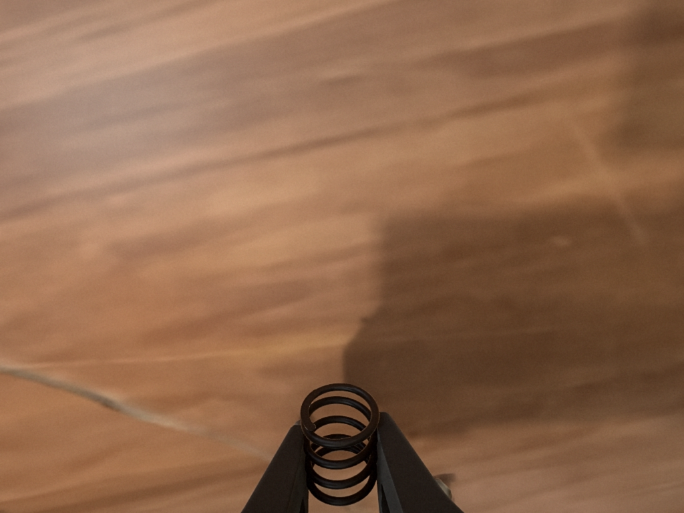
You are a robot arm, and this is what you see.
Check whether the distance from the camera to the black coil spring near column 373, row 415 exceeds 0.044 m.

Yes.

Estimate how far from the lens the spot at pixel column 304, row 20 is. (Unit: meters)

0.090

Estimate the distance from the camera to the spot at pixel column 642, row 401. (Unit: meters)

0.138

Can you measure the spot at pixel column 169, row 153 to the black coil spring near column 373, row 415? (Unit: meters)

0.074

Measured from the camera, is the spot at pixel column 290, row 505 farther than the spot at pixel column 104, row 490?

No.

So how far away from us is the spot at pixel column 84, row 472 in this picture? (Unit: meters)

0.145

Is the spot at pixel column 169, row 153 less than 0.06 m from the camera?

No.

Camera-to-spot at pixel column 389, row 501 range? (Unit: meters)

0.080

